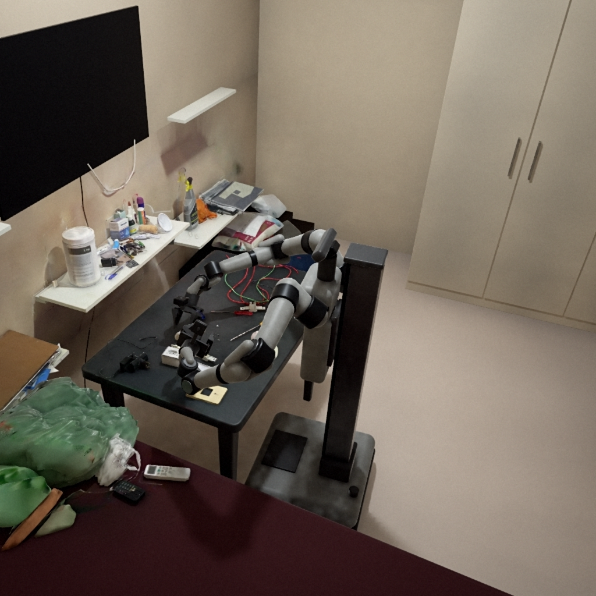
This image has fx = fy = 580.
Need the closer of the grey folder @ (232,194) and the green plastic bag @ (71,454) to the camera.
I'd say the green plastic bag.

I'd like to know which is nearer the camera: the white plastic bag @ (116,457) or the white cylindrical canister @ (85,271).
The white plastic bag.

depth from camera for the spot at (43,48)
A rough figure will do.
Estimated at 2.1 m.

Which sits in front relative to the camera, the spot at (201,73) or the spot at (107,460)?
The spot at (107,460) is the nearer one.

